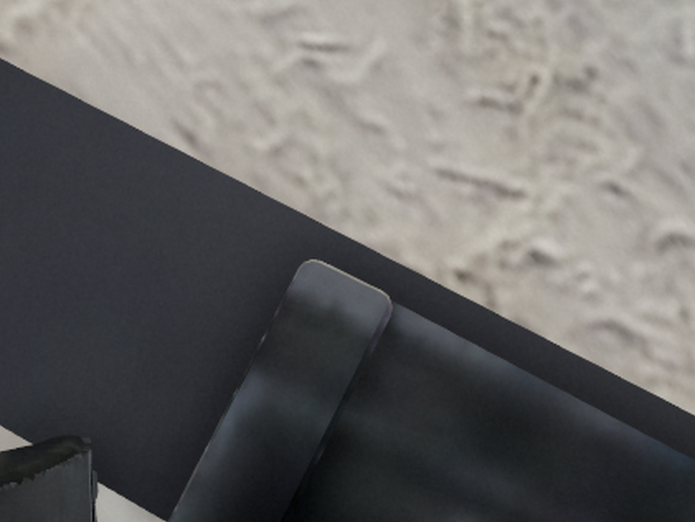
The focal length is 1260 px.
<question>Camera distance of the spot at (260, 521)? I need it in cm. Just the number.</question>
<answer>9.4</answer>
<question>Quick one: depth of the spot at (337, 387)? I need it in cm. Just the number.</question>
<answer>9.5</answer>
<question>Can you tell how far the spot at (256, 250) is from the camera? I need it in cm. Just the number.</question>
<answer>11.1</answer>
<question>How far off is the spot at (32, 124) from whoever took this picture? I need it in cm. Just the number.</question>
<answer>11.4</answer>
<question>How far is the spot at (108, 412) from me, looking through this camera? I need it in cm. Just the number.</question>
<answer>10.8</answer>
<question>Compute the depth of the spot at (649, 405) in camera coordinates. I need it in cm. Just the number.</question>
<answer>10.6</answer>
<question>What's the distance to the spot at (600, 435) from the camera position? I need it in cm. Just the number.</question>
<answer>9.7</answer>
